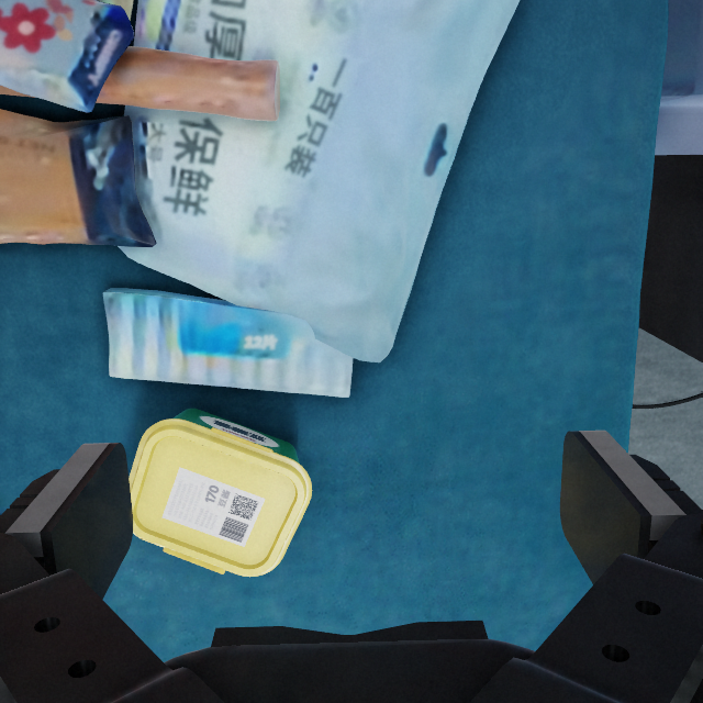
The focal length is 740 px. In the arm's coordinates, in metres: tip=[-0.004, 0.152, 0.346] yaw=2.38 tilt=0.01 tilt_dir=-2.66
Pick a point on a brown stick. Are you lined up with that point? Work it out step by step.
Brown stick: at (160, 68)
Spot straight below the gripper: (339, 273)
Error right in the image ≈ -0.085 m
Error up in the image ≈ 0.107 m
Image right, in the arm's axes = (cos(yaw), sin(yaw)) = (cos(2.38), sin(2.38)) = (-0.724, 0.690)
Image up, in the arm's axes = (-sin(yaw), cos(yaw)) = (-0.690, -0.724)
Move = error right × image right + error up × image up = -0.085 × (-0.724, 0.690) + 0.107 × (-0.690, -0.724) = (-0.012, -0.136) m
Target = tip + move = (-0.004, 0.152) + (-0.012, -0.136) = (-0.016, 0.016) m
Distance to move = √((-0.012)² + (-0.136)²) = 0.137 m
Lined up (within 0.02 m)? 0.137 ≥ 0.02, so no
